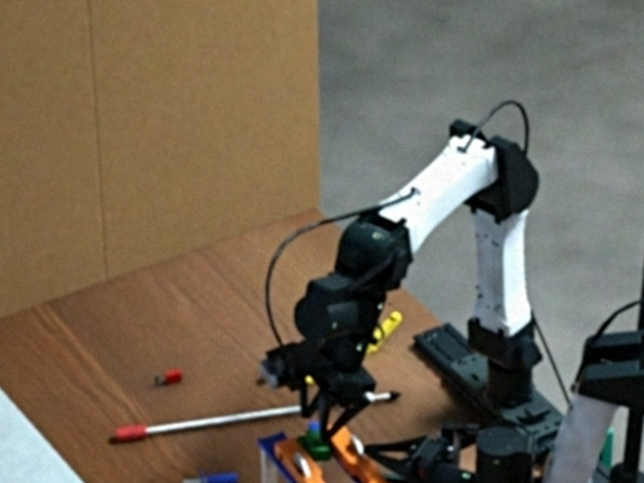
In this picture, how far from the camera is the spot at pixel column 425, row 218 in cm?
412 cm
In this picture, how far from the camera is the rod @ column 121, row 436 in cm?
446 cm
In this picture, how far from the camera is the orange wooden beam @ column 292, row 452 in cm?
418 cm
In this picture, how far from the camera is the spot at pixel column 502, row 384 in cm?
445 cm
In this picture, how far from the camera is the spot at pixel column 31, row 185 in cm?
461 cm
In this picture, how far from the camera is the spot at pixel column 225, row 395 in cm?
455 cm
How far does the camera sit from the spot at pixel column 394, row 459 in cm?
412 cm
